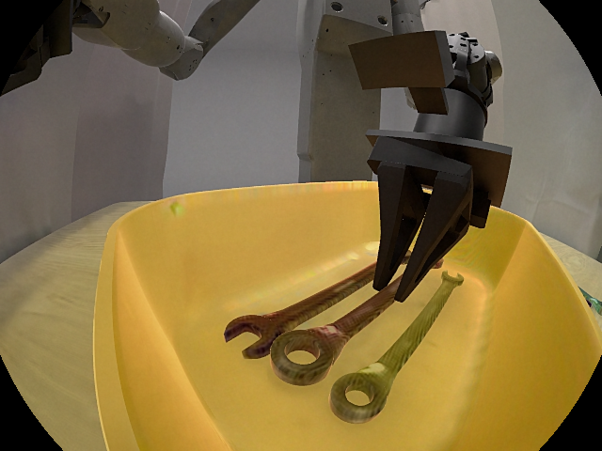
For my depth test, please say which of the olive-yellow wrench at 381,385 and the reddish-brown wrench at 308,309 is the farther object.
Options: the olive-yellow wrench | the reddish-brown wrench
the reddish-brown wrench
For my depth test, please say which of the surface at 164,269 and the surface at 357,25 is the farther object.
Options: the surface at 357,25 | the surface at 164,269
the surface at 357,25
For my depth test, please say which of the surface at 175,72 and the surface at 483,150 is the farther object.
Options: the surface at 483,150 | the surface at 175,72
the surface at 175,72
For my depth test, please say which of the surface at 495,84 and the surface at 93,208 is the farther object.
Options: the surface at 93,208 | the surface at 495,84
the surface at 495,84
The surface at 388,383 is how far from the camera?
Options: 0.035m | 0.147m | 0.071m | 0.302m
0.071m
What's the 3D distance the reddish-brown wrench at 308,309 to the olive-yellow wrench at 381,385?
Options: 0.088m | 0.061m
0.061m
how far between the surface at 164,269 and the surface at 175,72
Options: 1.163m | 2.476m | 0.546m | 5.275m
0.546m
